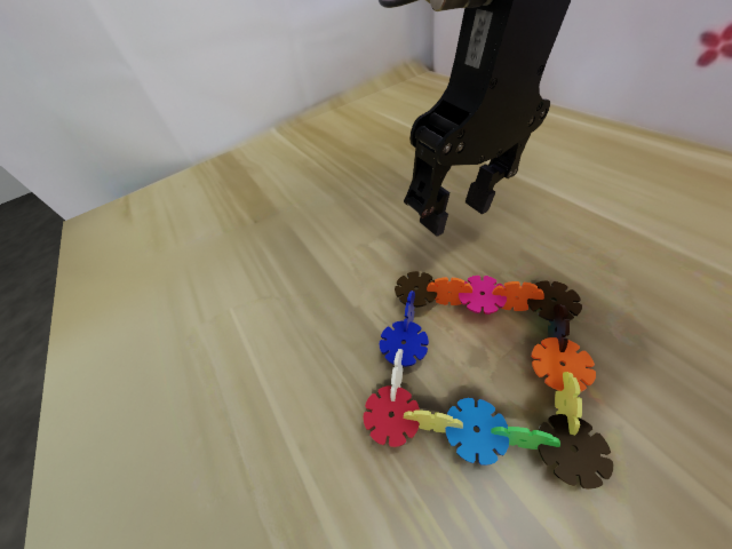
Going straight from the red snowflake block at (x=390, y=430) to the dark brown snowflake block at (x=591, y=450) covers 0.099 meters.
As far as I can tell, the dark brown snowflake block at (x=591, y=450) is 0.149 meters from the camera.
From where the picture was taken, the blue snowflake block at (x=467, y=442) is about 0.159 meters away.
From the orange snowflake block at (x=533, y=292) to the dark slotted snowflake disc at (x=559, y=327) it is 0.027 meters.
